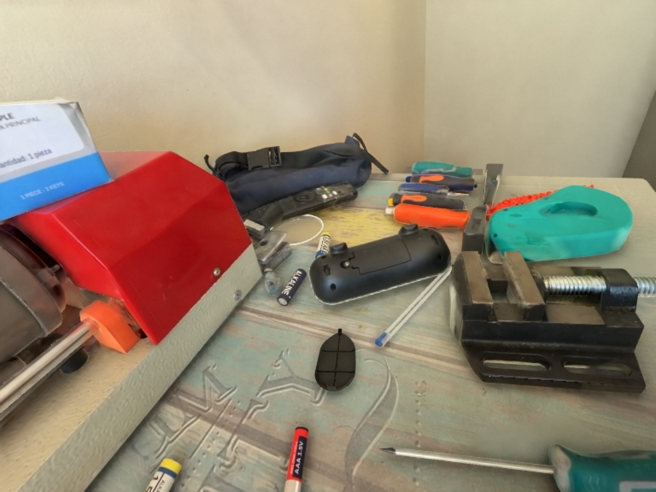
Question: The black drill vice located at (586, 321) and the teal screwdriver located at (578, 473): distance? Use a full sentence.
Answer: The 3D distance between the black drill vice located at (586, 321) and the teal screwdriver located at (578, 473) comes to 11.0 centimeters.

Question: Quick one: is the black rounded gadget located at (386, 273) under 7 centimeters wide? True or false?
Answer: True.

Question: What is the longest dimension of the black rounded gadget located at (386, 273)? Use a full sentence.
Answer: At its longest, the black rounded gadget located at (386, 273) measures roughly 15.0 centimeters.

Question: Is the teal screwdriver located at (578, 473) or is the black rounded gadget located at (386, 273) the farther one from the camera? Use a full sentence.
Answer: Of the teal screwdriver located at (578, 473) and the black rounded gadget located at (386, 273), the more distant from the viewpoint is the black rounded gadget.

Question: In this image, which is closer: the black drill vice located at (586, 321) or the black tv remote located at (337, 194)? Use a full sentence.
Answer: Comparing the black drill vice located at (586, 321) and the black tv remote located at (337, 194), the smaller distance from the camera belongs to the black drill vice.

